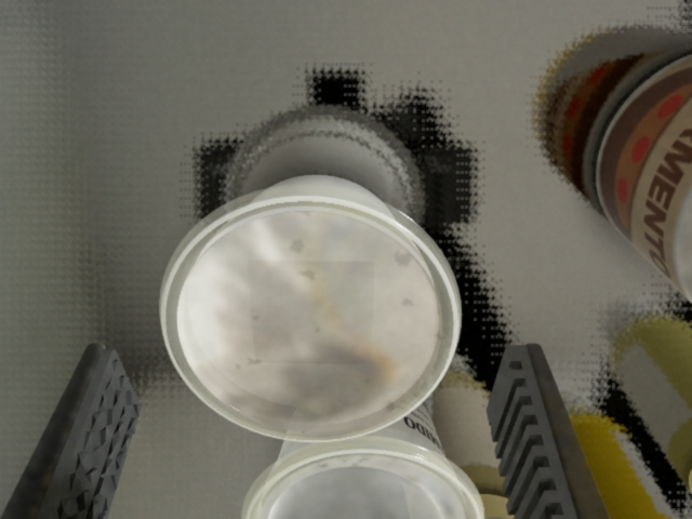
Work out how far the spot at 160,360 is from the camera's viewpoint. (in inches) Roughly is fine. Write numbers in words.
seven inches
For my depth test, please say which of the spot at 187,154 and the spot at 524,359 is the farther object.
the spot at 187,154
Please tell me the depth of the spot at 608,436 as seen from the camera. (in inches) Roughly is fine. Write numbers in words.
eight inches
How far is the spot at 524,359 to the spot at 50,202 in inches? Roughly is fine. Write numbers in words.
five inches
How far off is the spot at 180,176 from whoever took this picture in inches? Roughly is fine. Write numbers in words.
six inches
